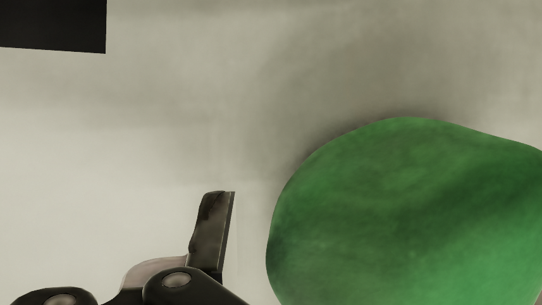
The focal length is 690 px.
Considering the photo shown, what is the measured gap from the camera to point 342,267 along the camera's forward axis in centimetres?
13.9

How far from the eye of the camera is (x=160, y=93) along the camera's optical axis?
0.546 feet

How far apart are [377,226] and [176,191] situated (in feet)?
0.206

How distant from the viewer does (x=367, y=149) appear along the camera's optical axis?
156 millimetres

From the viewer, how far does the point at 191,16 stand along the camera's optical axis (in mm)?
160

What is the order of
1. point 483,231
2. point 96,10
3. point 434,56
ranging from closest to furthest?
point 483,231 < point 96,10 < point 434,56

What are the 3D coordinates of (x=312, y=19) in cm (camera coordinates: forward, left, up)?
(16.5, -1.0, 3.2)

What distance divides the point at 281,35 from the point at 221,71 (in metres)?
0.017

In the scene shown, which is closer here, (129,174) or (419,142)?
(419,142)

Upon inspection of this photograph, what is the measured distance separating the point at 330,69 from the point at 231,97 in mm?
26

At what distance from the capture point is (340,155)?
15.6 cm

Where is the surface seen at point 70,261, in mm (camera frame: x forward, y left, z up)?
(183, 53, -29)

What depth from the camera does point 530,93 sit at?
0.185m

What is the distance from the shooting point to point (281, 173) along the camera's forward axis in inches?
7.18

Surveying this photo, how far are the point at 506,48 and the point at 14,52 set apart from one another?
12.1 centimetres

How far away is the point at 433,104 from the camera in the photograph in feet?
0.595

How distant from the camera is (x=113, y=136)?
0.169m

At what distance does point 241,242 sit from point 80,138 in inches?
2.05

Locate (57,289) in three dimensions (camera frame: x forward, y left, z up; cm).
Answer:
(11.4, 3.5, -2.3)

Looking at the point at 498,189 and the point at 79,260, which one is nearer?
the point at 498,189

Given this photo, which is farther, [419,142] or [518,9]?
[518,9]

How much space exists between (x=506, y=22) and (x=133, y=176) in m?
0.103

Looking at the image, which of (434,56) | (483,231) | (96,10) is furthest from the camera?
(434,56)
